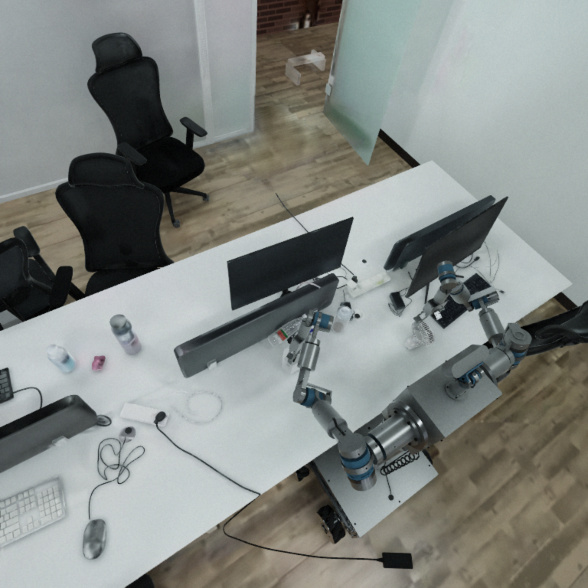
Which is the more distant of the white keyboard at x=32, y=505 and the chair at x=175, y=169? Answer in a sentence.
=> Looking at the white keyboard at x=32, y=505 and the chair at x=175, y=169, the one further back is the chair.
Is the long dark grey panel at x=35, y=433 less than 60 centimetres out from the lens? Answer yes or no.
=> No.
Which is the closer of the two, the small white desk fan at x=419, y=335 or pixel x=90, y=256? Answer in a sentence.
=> Between the small white desk fan at x=419, y=335 and pixel x=90, y=256, the one more in the foreground is the small white desk fan at x=419, y=335.
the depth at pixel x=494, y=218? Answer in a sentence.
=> From where the picture was taken, pixel x=494, y=218 is about 207 centimetres away.
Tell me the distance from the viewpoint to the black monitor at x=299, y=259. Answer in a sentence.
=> Seen from the camera, the black monitor at x=299, y=259 lies at a depth of 184 centimetres.
